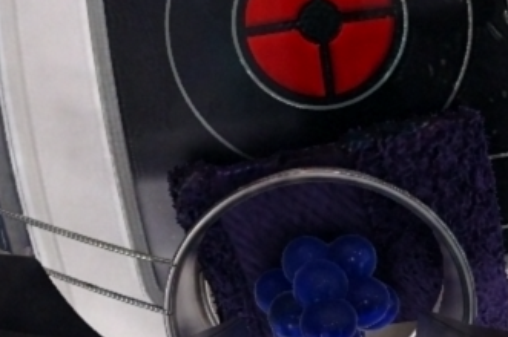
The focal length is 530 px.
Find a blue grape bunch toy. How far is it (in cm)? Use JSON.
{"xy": [344, 307], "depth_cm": 14.9}
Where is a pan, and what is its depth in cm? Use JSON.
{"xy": [178, 301], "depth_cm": 15.5}
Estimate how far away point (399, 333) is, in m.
0.180
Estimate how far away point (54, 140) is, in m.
0.189
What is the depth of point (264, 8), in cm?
17.8
